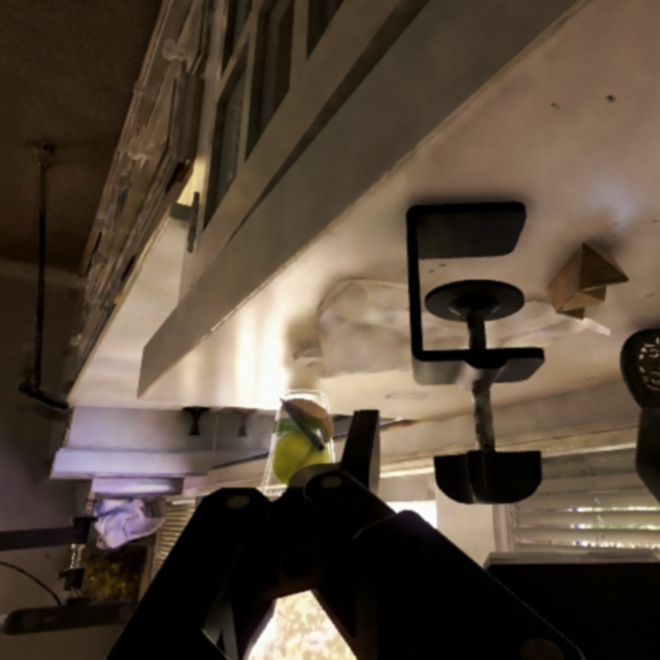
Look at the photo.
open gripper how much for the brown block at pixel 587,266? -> Approx. 0.030m.
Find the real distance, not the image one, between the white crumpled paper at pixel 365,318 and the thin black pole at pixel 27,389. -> Approx. 1.671m.
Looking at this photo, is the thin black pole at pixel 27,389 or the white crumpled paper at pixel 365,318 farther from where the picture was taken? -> The thin black pole.
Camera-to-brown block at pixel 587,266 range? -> Approx. 0.270m.
